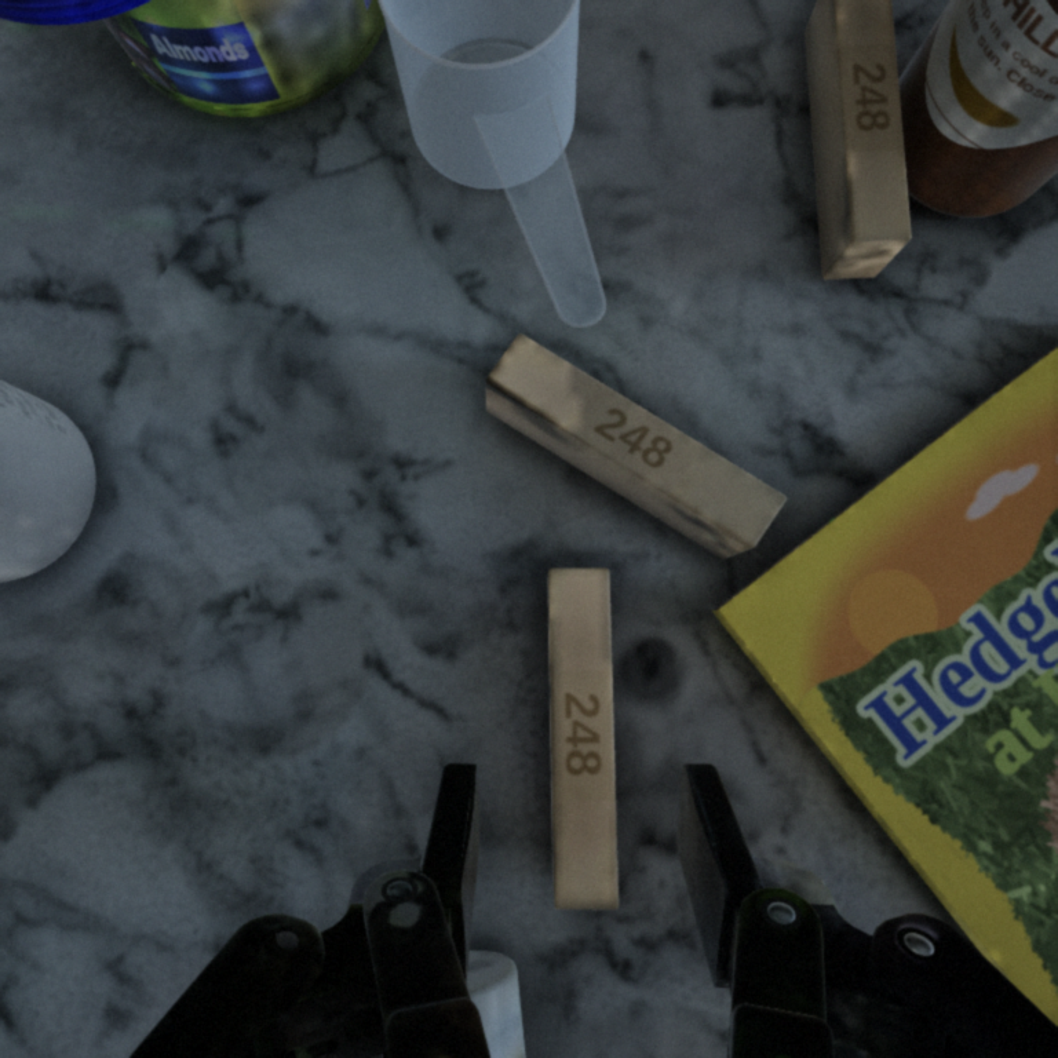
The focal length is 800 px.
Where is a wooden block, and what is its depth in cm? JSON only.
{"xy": [569, 708], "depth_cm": 18.1}
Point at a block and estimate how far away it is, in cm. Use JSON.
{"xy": [845, 47], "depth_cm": 20.2}
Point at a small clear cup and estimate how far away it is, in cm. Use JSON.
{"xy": [477, 99], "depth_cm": 18.8}
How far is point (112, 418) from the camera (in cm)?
21.9
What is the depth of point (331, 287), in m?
0.22
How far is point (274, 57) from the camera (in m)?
0.21
